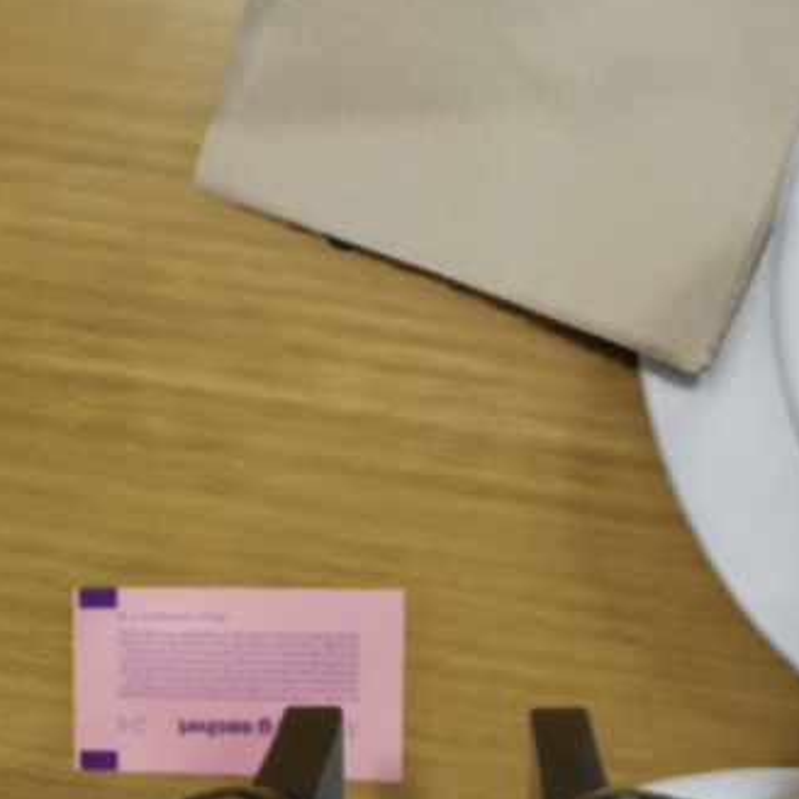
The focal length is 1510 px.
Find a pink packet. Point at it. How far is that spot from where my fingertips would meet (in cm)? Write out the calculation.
Where the fingertips would meet: pixel (435, 794), depth ≈ 18.8 cm
Pink packet: pixel (137, 671), depth ≈ 27.7 cm
Ahead = object depth - fingertip depth = 27.7 - 18.8 = 8.9 cm
Right of the fingertips ≈ -5.6 cm
Down from the fingertips ≈ 0.9 cm
Total distance = sqrt(ahead^2 + right^2 + down^2) = sqrt(8.9^2 + (-5.6)^2 + 0.9^2) = 10.6 cm
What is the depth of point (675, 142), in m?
0.275
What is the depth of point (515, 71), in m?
0.280
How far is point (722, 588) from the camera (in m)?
0.278
